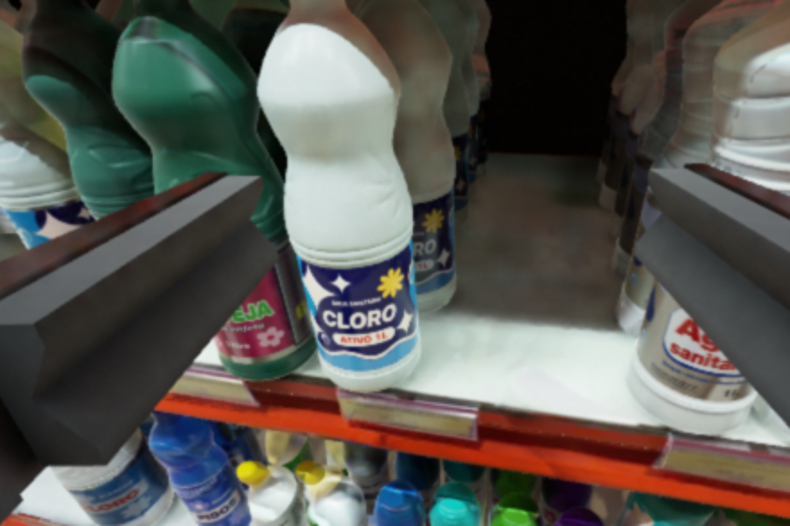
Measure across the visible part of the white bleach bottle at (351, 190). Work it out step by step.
Actual span ~ 7.2 cm
Edge pixels: (284, 205), (405, 179)
Apparent span = sqrt((405 - 284)**2 + (205 - 179)**2) = 124 px
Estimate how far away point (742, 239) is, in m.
0.07
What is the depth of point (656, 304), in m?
0.29
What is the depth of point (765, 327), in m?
0.07
